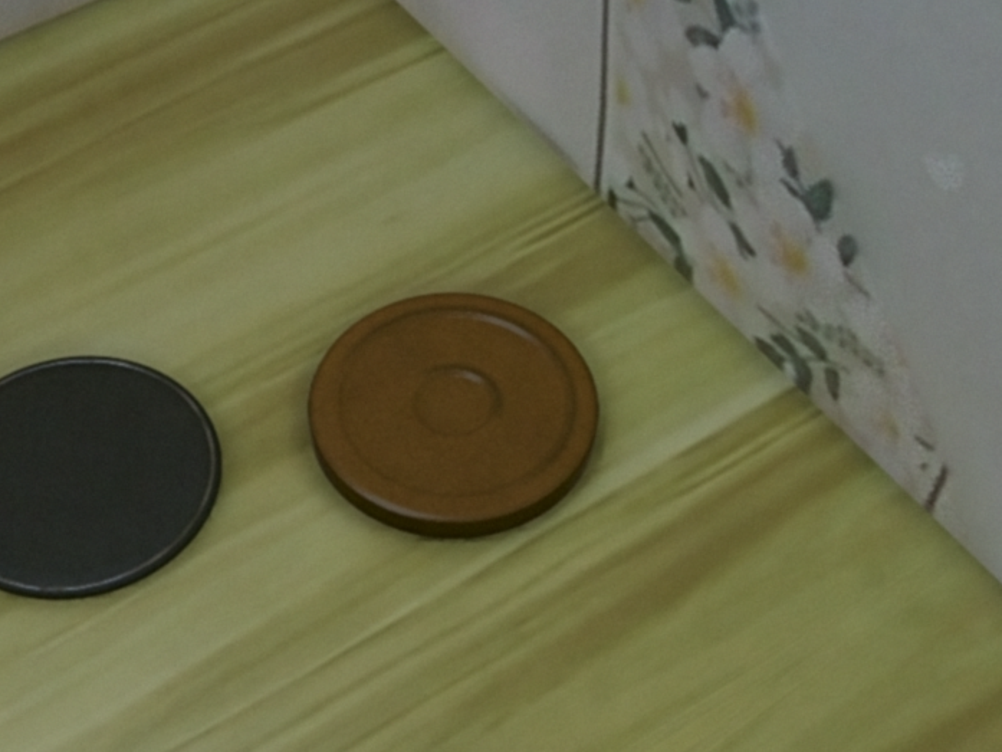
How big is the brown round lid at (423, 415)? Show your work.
True size: about 11.1 cm
Edge pixels: (307, 415), (599, 415)
Size in the image = 599 - 307 = 292 px
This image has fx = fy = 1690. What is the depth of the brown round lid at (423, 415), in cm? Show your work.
Depth = focal length * true size / size in the image = 1690 * 11.1 / 292 = 64.2 cm
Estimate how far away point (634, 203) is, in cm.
70.1
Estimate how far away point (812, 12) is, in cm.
53.1
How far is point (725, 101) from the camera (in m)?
0.589
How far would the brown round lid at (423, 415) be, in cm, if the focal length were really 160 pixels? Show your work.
Depth = focal length * true size / size in the image = 160 * 11.1 / 292 = 6.1 cm
